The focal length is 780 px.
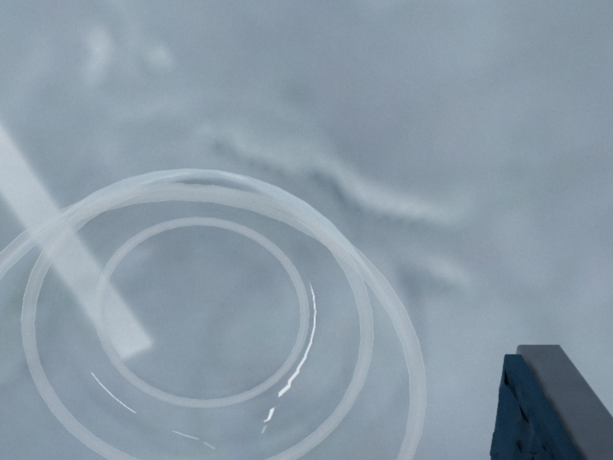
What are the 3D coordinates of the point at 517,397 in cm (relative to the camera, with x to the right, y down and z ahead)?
(2.7, 2.2, 10.2)

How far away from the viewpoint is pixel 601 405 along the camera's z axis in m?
0.096

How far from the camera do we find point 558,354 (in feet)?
0.349

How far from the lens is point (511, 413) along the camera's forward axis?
105 mm

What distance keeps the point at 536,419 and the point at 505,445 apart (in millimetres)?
12

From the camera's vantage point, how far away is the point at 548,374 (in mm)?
102

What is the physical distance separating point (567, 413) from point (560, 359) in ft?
0.041

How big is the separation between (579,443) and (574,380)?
1.3 centimetres

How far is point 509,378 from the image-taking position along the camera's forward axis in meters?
0.106

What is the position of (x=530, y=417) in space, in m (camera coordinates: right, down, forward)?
(0.027, 0.023, 0.097)

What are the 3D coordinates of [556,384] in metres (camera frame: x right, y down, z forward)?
(0.031, 0.019, 0.100)

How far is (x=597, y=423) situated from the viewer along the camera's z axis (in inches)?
3.63

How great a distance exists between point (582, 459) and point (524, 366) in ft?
0.062

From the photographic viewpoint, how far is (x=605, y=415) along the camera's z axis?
0.094 m

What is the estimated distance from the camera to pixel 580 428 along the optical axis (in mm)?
91

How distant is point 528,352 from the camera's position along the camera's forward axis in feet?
0.350
